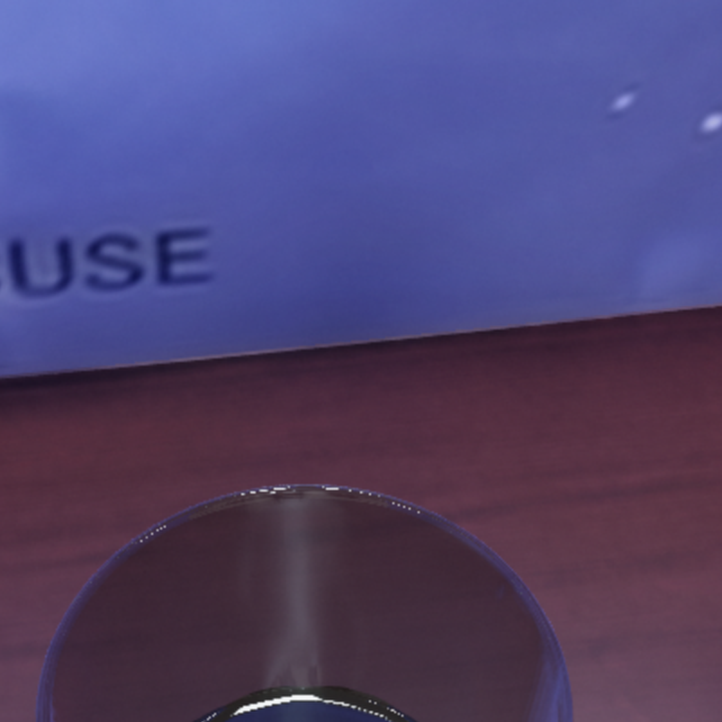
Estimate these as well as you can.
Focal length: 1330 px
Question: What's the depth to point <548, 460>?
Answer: ~35.6 centimetres

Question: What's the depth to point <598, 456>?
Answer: ~35.8 centimetres

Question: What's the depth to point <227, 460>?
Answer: ~35.4 centimetres

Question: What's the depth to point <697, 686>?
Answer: ~30.6 centimetres

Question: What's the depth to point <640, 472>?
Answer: ~35.4 centimetres

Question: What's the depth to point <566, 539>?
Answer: ~33.7 centimetres

